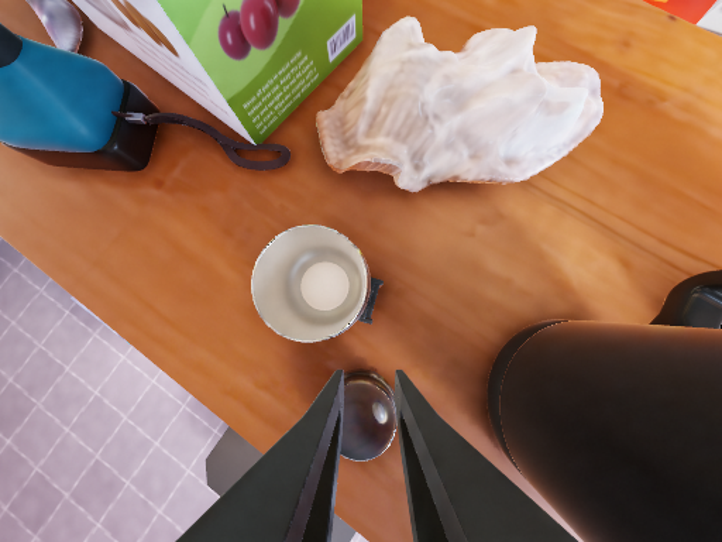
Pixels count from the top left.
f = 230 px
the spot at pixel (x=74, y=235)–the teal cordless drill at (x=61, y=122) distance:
10.0 centimeters
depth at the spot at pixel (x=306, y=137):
22.6 centimeters
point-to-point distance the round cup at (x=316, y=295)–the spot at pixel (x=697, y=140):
38.7 centimeters
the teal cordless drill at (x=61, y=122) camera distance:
17.1 centimeters
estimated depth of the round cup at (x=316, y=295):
18.8 centimeters
